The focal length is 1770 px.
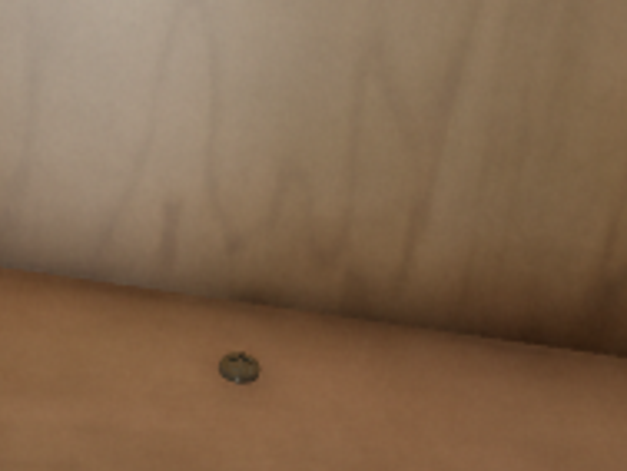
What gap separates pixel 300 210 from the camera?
405mm

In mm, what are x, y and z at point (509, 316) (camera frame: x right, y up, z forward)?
(46, -19, 419)

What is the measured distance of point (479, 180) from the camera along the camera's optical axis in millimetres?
400

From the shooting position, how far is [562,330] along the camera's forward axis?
1.380ft

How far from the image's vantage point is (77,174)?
40.0cm

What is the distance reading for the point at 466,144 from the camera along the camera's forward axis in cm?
39.5

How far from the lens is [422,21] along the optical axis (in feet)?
1.247

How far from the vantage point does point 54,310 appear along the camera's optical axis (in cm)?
40.2

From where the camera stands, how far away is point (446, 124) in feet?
1.289

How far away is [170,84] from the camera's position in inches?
15.29

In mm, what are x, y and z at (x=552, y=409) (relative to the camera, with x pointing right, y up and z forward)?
(54, -39, 401)

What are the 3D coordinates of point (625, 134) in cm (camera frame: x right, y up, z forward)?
(7.0, 2.3, 39.4)

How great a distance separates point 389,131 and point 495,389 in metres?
0.064
